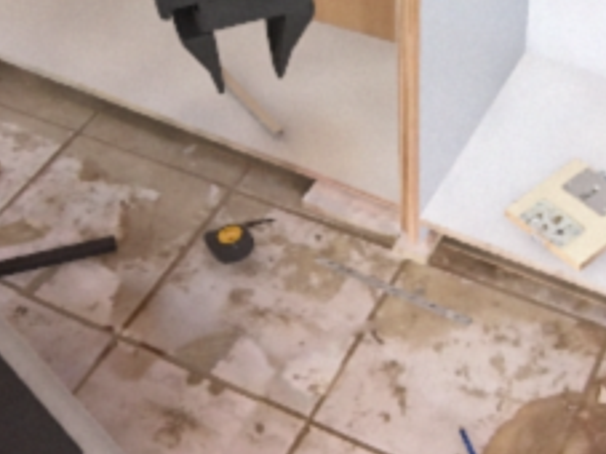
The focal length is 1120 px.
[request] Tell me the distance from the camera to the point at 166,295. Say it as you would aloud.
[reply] one hundred sixty-one centimetres
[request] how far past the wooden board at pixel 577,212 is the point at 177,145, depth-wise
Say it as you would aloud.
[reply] twenty-eight centimetres
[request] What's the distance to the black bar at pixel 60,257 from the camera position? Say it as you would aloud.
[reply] one hundred sixty-five centimetres
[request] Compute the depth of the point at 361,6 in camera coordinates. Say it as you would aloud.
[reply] one hundred eighty-one centimetres
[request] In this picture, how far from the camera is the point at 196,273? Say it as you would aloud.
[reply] one hundred sixty-three centimetres
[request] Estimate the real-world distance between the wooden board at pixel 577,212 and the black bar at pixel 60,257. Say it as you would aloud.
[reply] seventy-four centimetres
